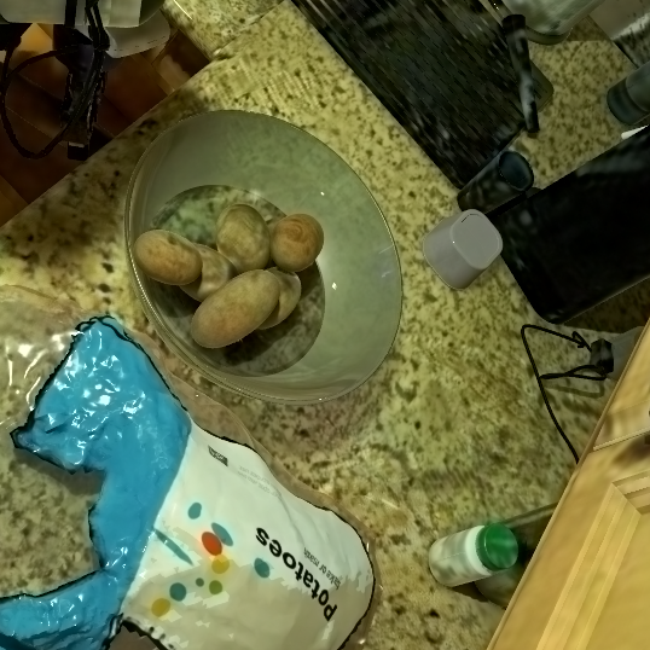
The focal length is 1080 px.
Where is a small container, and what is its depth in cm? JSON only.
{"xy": [476, 239], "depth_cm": 123.7}
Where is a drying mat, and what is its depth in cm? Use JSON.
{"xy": [460, 46], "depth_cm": 143.3}
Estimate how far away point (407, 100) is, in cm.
133.0
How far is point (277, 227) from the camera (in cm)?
105.5
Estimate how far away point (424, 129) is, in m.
1.32
